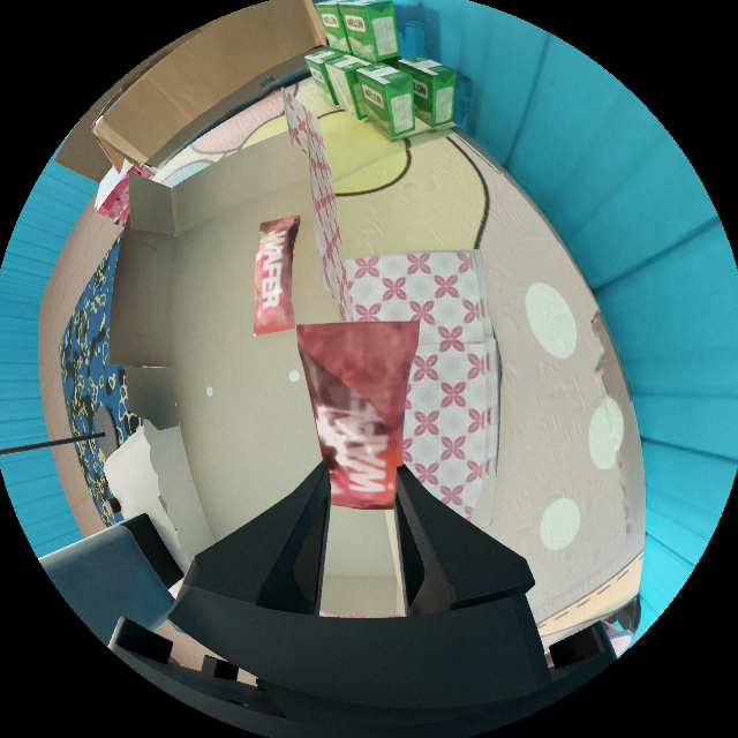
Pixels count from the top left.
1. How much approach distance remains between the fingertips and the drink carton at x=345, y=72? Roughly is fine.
~0.14 meters
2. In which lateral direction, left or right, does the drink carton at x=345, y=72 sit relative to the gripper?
left
